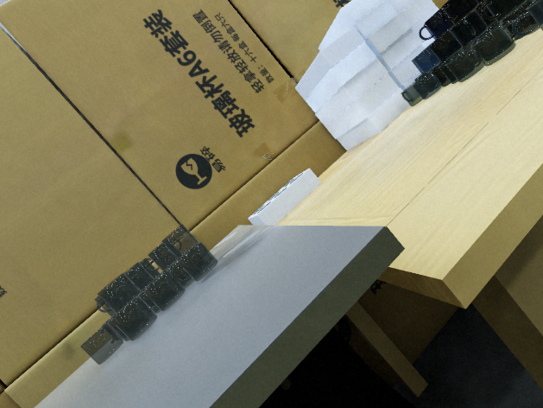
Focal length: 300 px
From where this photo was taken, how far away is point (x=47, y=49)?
91.4 cm.
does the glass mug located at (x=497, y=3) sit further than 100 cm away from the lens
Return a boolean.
False
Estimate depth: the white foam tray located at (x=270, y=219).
83.0 cm.
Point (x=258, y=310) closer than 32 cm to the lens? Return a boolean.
True
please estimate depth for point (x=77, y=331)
85.1 cm.
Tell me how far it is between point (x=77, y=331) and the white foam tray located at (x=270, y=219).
63.7 cm.
